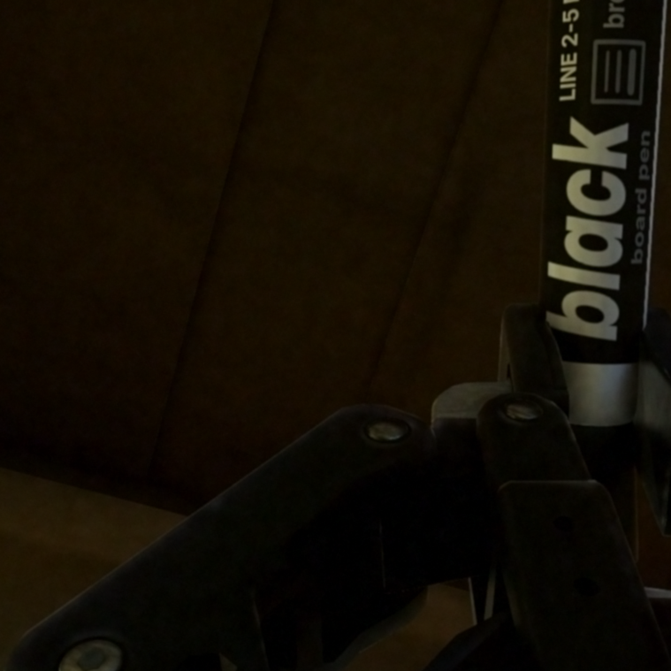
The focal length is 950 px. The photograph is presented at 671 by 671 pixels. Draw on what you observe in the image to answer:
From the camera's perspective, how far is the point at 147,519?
0.37m

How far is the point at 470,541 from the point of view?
0.12m

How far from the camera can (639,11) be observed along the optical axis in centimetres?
13.9

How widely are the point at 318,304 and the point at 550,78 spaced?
301mm

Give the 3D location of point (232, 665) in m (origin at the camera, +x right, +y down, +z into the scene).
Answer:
(-0.009, 0.028, 0.082)

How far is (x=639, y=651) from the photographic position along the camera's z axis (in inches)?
3.02

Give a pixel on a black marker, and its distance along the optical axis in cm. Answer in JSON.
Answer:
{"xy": [605, 92], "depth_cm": 14.1}

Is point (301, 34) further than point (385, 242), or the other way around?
point (385, 242)

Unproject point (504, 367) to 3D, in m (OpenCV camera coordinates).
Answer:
(0.028, 0.005, 0.157)

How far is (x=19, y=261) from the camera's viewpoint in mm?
439

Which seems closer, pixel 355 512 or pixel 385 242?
pixel 355 512

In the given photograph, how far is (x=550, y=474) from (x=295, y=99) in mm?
329

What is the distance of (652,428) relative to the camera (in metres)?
0.14

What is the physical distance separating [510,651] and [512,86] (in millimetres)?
348

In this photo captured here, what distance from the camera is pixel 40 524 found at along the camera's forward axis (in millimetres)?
360

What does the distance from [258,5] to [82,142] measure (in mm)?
98

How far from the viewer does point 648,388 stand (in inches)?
5.63
